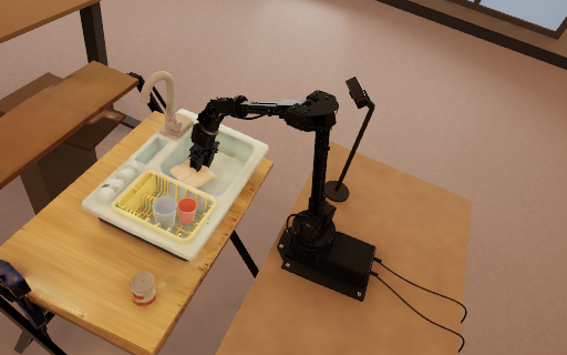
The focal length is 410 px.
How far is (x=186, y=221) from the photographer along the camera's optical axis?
90.6cm

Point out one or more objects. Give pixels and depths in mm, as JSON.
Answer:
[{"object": "light blue cup", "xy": [162, 210], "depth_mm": 894}, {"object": "yellow dish rack", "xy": [126, 200], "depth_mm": 884}, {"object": "container", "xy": [146, 288], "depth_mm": 777}, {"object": "red cup", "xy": [184, 209], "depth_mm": 926}]

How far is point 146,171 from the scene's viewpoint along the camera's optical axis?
0.93 m

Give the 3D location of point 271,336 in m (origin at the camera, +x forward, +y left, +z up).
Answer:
(0.845, 0.024, -0.326)

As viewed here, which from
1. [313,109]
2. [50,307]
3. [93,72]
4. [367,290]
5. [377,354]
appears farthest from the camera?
[93,72]

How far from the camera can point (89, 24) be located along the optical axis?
6.067 feet

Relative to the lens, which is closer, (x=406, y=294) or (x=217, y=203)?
(x=217, y=203)

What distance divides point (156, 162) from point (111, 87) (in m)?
0.31

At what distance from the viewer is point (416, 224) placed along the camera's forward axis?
113.3 cm

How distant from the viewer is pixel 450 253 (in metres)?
1.09

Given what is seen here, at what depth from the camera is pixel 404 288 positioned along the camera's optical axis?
0.98 metres

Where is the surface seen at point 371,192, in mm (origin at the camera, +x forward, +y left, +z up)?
(1183, -253, -43)

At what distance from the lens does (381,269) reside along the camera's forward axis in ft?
3.31

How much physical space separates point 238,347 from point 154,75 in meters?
0.59

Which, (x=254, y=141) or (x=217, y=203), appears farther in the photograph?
(x=254, y=141)

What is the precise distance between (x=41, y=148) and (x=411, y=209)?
0.95 metres

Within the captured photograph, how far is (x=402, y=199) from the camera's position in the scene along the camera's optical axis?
1.19 meters

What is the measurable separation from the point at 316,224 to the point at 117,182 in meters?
0.43
